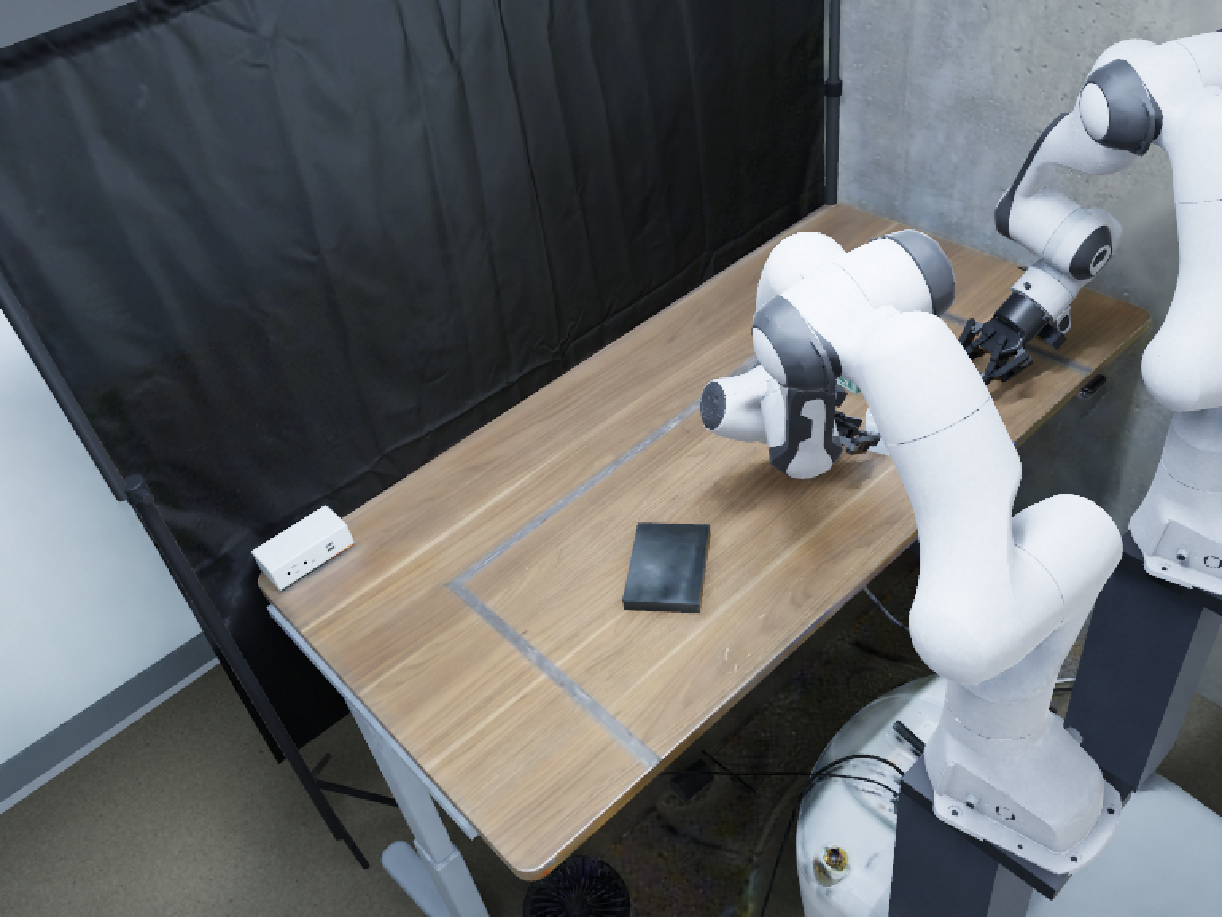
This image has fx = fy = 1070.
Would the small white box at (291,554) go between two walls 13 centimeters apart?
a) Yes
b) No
a)
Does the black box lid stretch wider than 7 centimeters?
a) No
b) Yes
b)
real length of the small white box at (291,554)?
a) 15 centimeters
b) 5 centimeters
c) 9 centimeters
a)
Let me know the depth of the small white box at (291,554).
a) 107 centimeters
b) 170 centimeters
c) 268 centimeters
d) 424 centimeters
b)
